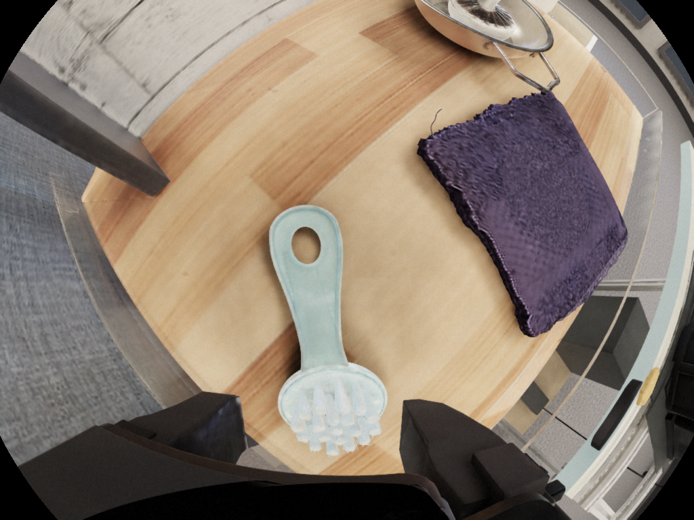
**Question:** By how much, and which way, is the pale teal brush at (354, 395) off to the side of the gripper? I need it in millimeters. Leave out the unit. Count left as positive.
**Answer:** -11

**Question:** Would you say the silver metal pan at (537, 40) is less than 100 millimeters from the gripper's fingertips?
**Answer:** No.

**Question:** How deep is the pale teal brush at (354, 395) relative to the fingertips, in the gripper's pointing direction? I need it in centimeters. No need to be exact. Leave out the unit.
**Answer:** 1

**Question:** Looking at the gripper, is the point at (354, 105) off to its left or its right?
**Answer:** right

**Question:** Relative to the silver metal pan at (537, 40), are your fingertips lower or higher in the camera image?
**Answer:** Lower.

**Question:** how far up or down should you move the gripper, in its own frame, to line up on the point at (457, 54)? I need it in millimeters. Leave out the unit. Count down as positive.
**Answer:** -178

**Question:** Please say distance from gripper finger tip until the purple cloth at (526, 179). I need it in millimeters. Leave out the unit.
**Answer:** 132

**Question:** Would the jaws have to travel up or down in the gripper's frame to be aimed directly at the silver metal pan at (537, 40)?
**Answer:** up

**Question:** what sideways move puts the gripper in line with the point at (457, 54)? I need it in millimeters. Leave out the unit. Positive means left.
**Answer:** -75

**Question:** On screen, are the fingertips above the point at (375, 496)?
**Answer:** Yes.

